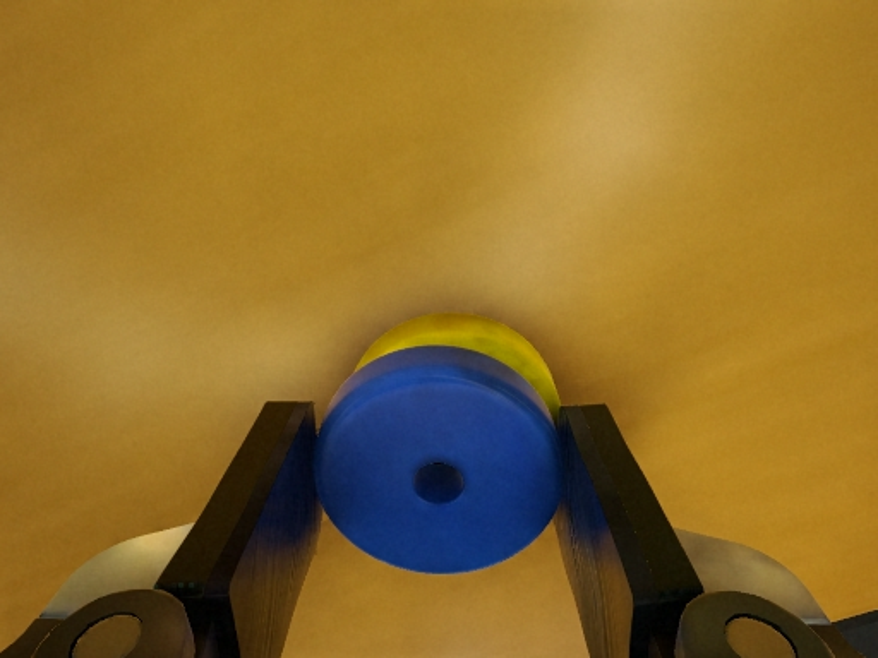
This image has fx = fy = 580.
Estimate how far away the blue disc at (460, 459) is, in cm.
8.5
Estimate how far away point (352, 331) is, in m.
0.098
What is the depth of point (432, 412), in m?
0.082
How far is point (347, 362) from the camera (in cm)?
10.1
